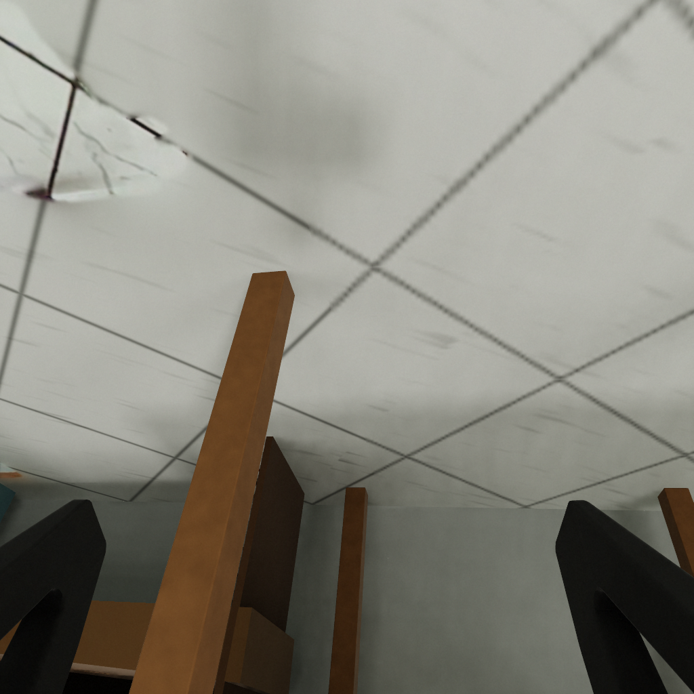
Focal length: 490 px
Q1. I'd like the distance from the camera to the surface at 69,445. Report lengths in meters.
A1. 1.183 m

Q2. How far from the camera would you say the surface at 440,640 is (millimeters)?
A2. 1101 mm

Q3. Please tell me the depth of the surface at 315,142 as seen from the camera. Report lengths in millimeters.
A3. 536 mm

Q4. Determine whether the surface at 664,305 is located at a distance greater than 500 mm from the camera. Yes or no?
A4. Yes

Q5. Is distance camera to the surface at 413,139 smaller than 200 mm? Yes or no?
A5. No

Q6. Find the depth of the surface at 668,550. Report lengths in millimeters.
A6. 1143 mm

